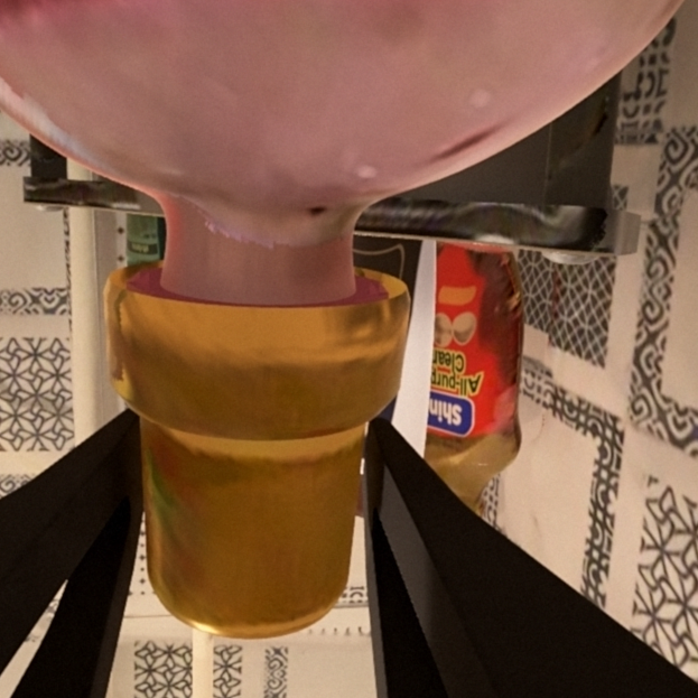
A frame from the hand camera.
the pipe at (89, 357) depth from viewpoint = 549 mm
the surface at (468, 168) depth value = 308 mm
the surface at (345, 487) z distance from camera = 99 mm
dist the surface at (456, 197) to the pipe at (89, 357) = 356 mm
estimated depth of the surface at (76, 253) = 524 mm
